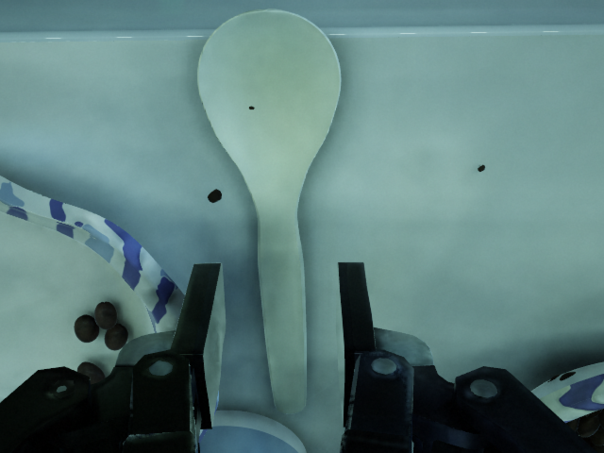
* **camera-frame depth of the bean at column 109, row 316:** 23 centimetres.
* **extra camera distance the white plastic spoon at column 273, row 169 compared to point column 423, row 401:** 6 centimetres.
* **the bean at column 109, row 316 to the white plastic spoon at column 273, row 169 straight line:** 8 centimetres.
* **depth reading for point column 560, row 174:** 21 centimetres.
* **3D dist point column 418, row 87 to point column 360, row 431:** 11 centimetres.
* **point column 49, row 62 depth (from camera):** 19 centimetres.
